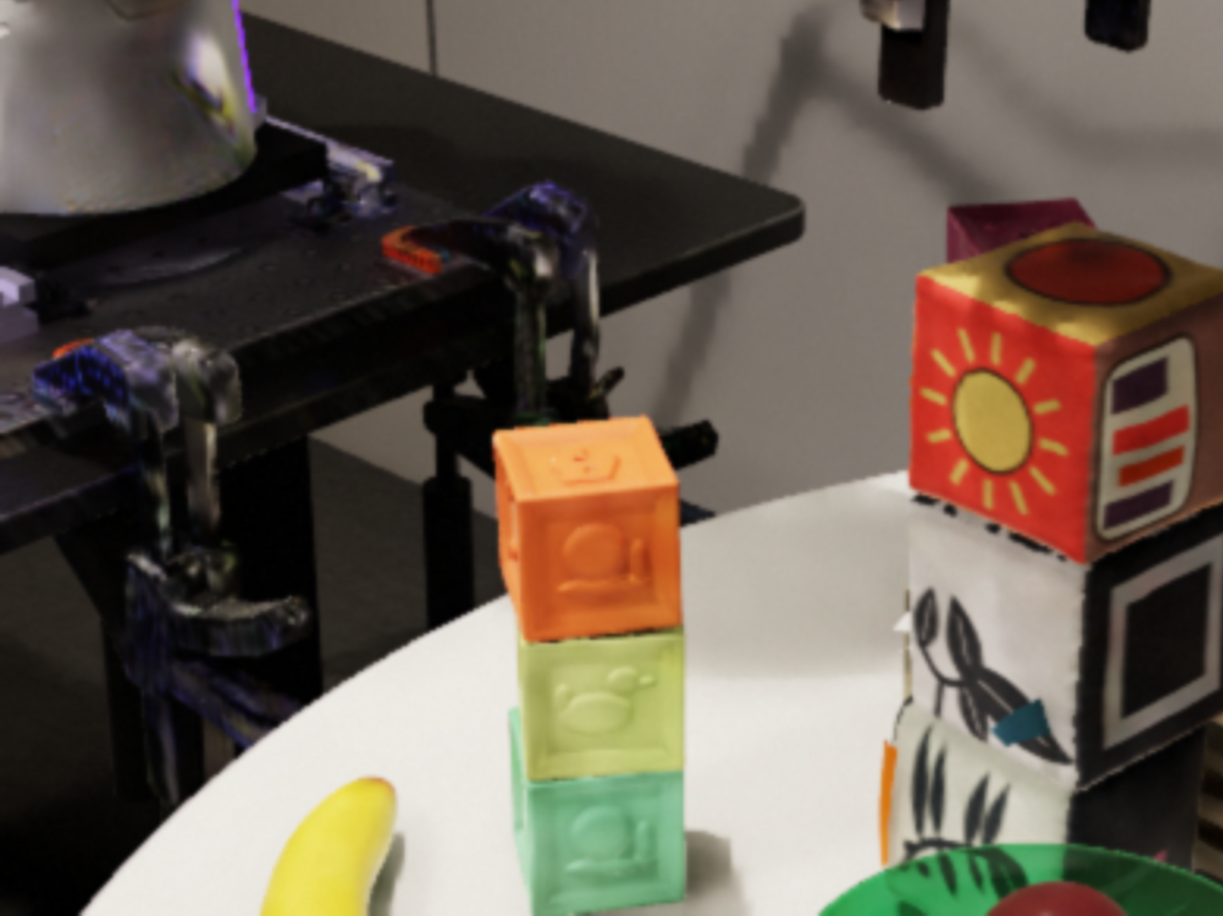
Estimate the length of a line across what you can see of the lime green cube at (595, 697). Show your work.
Actual span ≈ 5.6 cm
Opposite edges: (517, 697), (685, 697)
Span in the image = 685 - 517 = 168 px
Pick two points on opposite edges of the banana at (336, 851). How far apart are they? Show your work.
Actual span ≈ 3.1 cm
Opposite edges: (292, 836), (379, 866)
Span in the image = √((379 - 292)² + (866 - 836)²) = 92 px
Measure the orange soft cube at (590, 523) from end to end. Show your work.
Actual span ≈ 7.3 cm
Opposite edges: (580, 423), (601, 632)
Span in the image = √((601 - 580)² + (632 - 423)²) = 210 px
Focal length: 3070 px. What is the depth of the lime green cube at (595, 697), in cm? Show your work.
Distance = focal length · actual span / span in the image = 3070 · 5.6 / 168 = 102.3 cm
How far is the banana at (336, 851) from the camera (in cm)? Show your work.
Distance = focal length · actual span / span in the image = 3070 · 3.1 / 92 = 103.4 cm
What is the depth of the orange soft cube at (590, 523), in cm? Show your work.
Distance = focal length · actual span / span in the image = 3070 · 7.3 / 210 = 106.7 cm
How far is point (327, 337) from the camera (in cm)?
137.3
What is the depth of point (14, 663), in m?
2.70
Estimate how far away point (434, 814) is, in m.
1.11
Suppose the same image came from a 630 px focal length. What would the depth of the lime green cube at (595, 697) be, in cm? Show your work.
Distance = focal length · actual span / span in the image = 630 · 5.6 / 168 = 21.0 cm
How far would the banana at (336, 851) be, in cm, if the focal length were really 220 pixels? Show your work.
Distance = focal length · actual span / span in the image = 220 · 3.1 / 92 = 7.4 cm
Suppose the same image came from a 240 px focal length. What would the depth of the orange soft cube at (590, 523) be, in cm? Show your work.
Distance = focal length · actual span / span in the image = 240 · 7.3 / 210 = 8.3 cm
